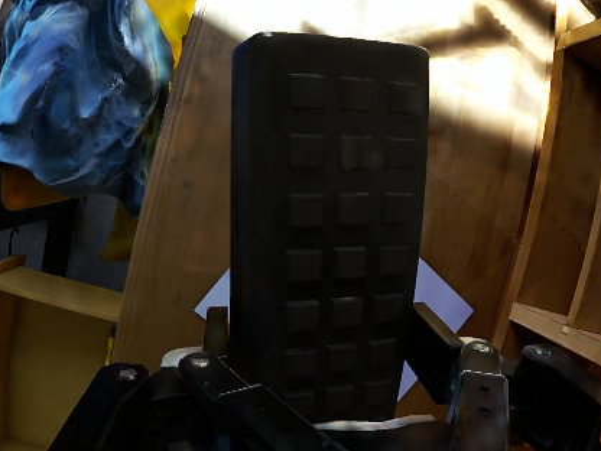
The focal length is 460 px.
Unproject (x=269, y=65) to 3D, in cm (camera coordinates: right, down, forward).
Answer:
(-0.8, -4.3, 12.1)

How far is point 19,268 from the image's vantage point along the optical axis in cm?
61.2

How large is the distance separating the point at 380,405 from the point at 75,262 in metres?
1.244

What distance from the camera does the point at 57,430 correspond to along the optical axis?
0.648 meters

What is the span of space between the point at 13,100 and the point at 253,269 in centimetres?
41.5

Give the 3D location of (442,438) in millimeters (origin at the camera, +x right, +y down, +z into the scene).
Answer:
(32, 45, 90)

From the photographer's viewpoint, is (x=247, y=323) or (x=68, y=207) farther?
(x=68, y=207)

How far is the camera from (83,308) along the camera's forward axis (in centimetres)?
53.7

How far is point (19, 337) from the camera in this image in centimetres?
62.8

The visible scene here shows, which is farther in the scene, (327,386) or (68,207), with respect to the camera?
(68,207)

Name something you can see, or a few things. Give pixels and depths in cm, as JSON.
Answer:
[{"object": "blue cloth", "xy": [88, 57], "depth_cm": 47.3}]

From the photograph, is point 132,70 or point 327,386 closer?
point 327,386

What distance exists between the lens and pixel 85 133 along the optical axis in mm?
486

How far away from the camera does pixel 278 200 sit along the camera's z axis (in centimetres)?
13.2

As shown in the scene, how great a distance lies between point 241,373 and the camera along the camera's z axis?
0.157 m

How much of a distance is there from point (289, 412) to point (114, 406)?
39mm

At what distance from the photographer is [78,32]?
47.0 centimetres

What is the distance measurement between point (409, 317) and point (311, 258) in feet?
0.148
